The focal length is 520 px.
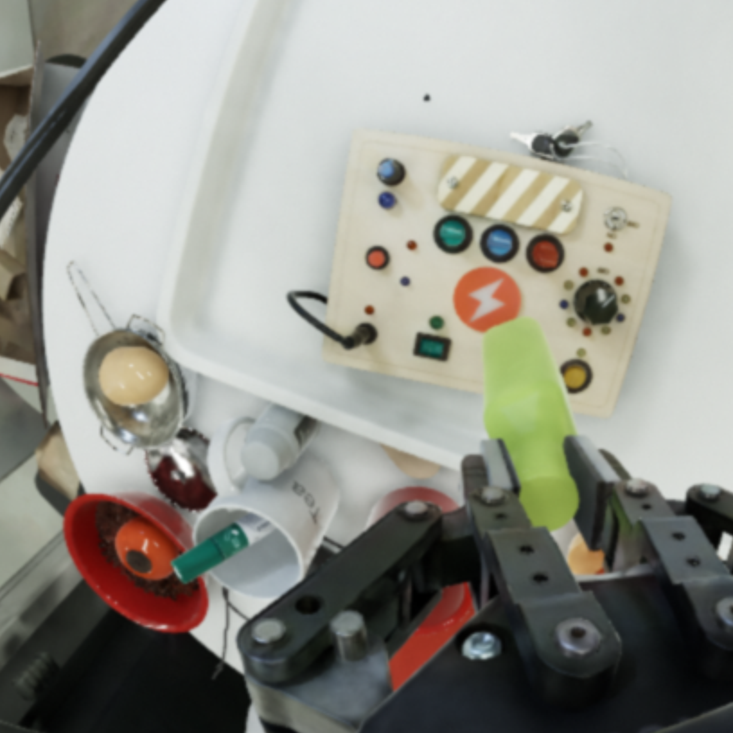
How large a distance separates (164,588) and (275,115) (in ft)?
1.427

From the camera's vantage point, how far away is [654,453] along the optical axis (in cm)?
34.1

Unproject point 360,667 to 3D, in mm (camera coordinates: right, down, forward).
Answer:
(-2, 49, 75)

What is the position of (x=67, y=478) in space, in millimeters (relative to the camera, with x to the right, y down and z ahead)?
(-377, 137, 566)

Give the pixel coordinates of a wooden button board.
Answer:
(491, 220)

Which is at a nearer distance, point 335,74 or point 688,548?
point 688,548

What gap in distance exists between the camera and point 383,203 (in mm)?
291

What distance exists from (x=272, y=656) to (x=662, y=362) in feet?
1.101

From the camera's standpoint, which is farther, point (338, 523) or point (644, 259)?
point (338, 523)

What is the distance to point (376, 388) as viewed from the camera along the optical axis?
0.369m

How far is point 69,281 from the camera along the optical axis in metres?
0.404

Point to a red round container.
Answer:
[74,529]

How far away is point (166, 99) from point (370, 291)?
221mm

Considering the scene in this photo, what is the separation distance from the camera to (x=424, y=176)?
0.940 ft

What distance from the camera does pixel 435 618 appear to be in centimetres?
34.4

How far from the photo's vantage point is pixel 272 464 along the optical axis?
328mm

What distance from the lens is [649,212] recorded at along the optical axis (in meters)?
0.264

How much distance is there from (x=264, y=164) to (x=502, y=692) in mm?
341

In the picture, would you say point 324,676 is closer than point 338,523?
Yes
